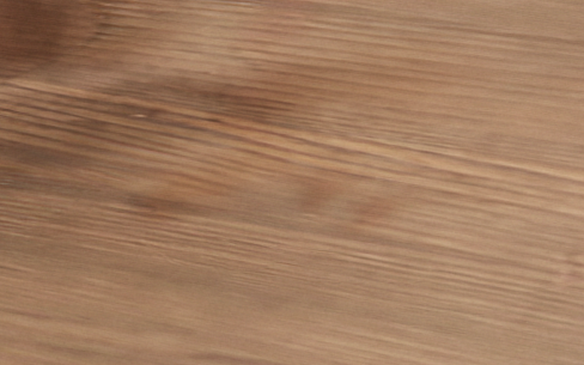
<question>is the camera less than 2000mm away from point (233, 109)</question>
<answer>Yes</answer>
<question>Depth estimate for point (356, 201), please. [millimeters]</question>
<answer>938mm</answer>
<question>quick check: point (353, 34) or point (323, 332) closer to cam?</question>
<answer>Point (323, 332)</answer>
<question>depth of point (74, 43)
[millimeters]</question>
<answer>1091mm</answer>
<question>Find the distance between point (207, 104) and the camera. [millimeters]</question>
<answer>1025mm</answer>
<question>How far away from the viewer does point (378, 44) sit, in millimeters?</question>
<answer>1078mm</answer>
